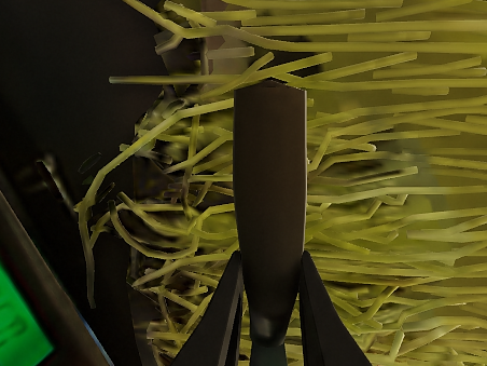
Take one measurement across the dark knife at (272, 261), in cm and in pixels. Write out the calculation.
True span ≈ 2.2 cm
Endpoints: (241, 261), (300, 261)
Span in the image = 300 - 241 = 59 px
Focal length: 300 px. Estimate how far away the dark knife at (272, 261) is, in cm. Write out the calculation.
Depth = focal length * true span / span in the image = 300 * 2.2 / 59 = 11.2 cm
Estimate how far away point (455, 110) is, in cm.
11.7
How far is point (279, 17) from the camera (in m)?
0.122
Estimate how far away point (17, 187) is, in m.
0.161
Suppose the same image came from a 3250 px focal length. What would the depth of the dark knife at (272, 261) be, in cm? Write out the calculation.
Depth = focal length * true span / span in the image = 3250 * 2.2 / 59 = 121.2 cm
